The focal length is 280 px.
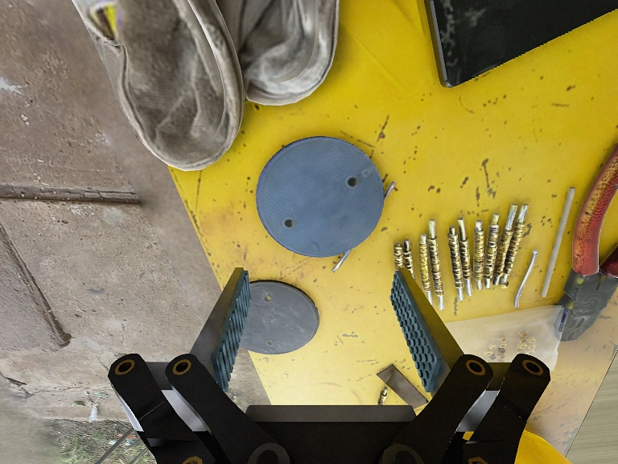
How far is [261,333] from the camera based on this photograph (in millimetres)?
252

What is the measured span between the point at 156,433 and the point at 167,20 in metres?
0.179

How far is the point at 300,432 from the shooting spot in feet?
0.275

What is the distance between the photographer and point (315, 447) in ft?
0.264

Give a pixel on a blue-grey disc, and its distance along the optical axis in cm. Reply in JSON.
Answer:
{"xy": [344, 205], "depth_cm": 19.0}

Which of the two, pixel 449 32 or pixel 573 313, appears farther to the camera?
pixel 573 313

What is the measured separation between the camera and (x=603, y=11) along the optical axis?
0.453ft

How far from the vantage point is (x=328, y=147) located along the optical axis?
6.81 inches

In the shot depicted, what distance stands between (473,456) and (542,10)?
19.5 cm

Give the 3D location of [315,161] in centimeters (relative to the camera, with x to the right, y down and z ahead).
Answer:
(0.4, -4.5, 17.7)

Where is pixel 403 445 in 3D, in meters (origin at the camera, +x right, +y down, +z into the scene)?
(0.026, 0.058, 0.076)

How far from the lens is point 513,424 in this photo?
8.2 centimetres

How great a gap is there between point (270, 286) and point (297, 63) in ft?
0.517

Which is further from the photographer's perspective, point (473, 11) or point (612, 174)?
point (612, 174)

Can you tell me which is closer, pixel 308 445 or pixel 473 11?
pixel 308 445

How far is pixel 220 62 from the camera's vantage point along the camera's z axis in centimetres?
14.0

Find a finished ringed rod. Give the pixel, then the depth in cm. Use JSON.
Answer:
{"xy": [488, 260], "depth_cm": 21.1}

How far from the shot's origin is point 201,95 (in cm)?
15.9

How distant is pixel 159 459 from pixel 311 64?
16.9cm

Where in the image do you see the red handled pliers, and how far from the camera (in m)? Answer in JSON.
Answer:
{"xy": [590, 297], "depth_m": 0.221}

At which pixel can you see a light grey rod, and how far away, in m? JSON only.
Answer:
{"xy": [548, 276], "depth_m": 0.222}
